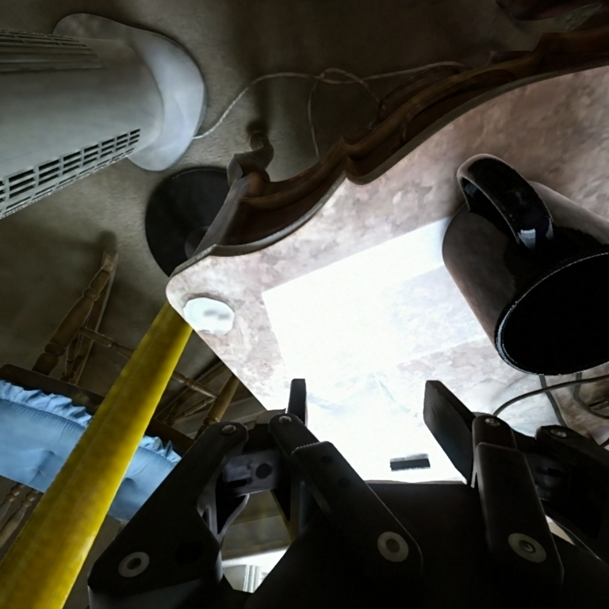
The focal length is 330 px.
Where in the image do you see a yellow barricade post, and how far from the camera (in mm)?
[102,452], 362 mm

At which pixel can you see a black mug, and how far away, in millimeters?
(493,251), 183 millimeters

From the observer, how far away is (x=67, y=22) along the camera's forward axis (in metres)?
0.587

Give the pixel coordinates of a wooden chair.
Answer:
[69,332]

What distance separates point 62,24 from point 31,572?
0.809 metres

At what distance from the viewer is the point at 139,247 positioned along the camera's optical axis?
86.9 cm

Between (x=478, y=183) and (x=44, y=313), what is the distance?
1.214 meters

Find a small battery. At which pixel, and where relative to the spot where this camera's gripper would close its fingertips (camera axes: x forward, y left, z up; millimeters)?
[397,465], offset (257, -89, -159)

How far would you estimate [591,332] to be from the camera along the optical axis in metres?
0.195

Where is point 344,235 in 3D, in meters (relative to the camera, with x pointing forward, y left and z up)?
(0.245, -0.029, 0.051)

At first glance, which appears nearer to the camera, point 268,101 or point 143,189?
point 268,101

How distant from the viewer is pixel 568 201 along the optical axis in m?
0.187

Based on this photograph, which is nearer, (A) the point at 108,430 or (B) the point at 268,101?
(A) the point at 108,430

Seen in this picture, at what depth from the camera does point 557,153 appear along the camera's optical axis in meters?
0.210

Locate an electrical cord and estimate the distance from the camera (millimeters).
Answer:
[600, 378], 288 millimeters

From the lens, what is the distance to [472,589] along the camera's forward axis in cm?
6.2

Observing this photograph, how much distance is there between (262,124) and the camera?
0.695 meters

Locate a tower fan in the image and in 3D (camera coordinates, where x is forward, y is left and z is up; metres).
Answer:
[73, 116], at (0.385, 0.266, 0.217)

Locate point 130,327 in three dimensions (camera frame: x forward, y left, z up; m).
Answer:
(1.037, 0.541, -0.073)

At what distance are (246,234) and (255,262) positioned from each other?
6.7 centimetres

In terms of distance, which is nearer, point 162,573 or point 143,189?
point 162,573

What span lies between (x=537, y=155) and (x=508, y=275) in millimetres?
101

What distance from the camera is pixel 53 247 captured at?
2.861 ft
